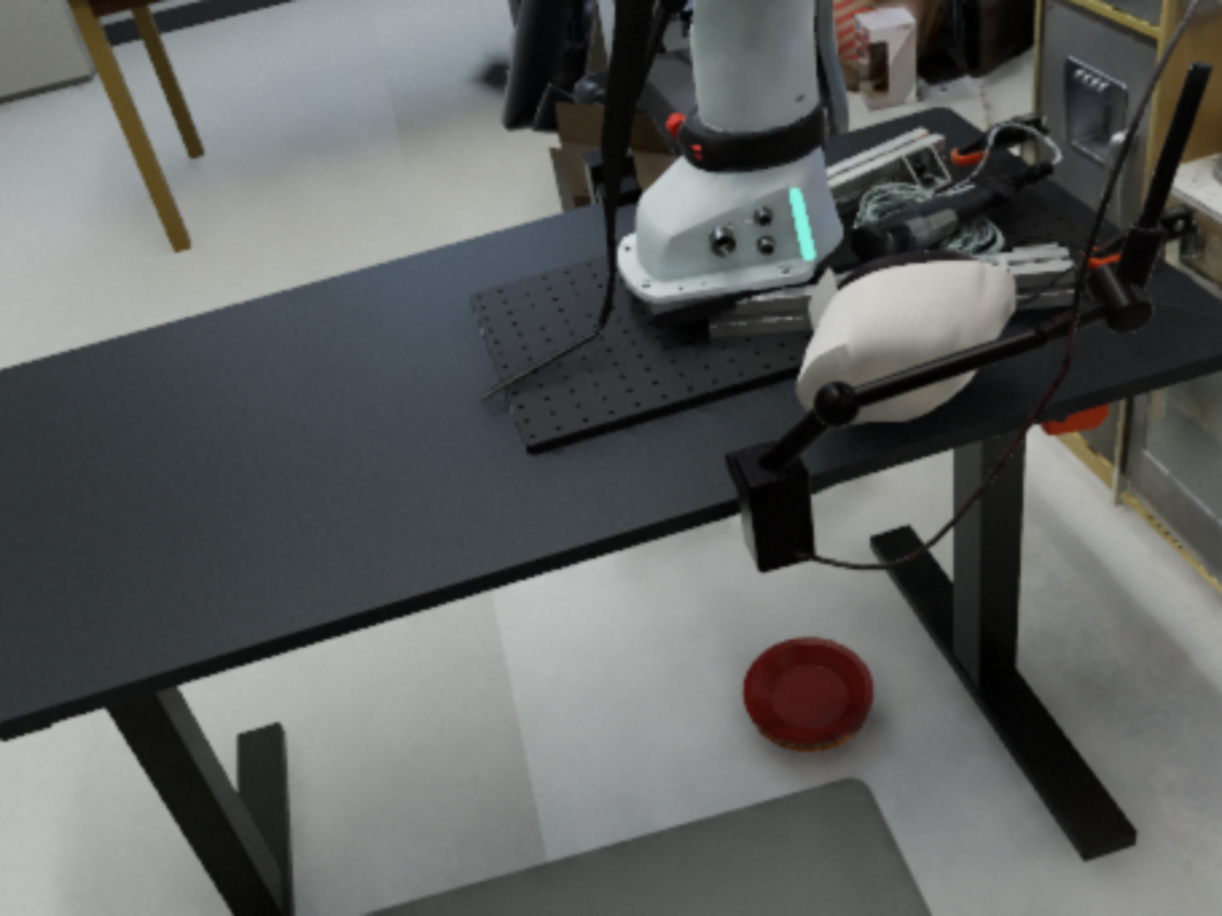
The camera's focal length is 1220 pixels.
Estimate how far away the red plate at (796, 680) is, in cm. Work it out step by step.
Actual span ≈ 17.3 cm
Edge pixels: (744, 690), (872, 690)
Span in the image = 872 − 744 = 128 px
Distance from the camera = focal length × actual span ÷ span in the image = 1220 × 17.3 ÷ 128 = 164.9 cm
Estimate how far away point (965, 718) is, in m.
1.646
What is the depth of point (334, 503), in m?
1.112
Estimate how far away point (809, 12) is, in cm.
105.5
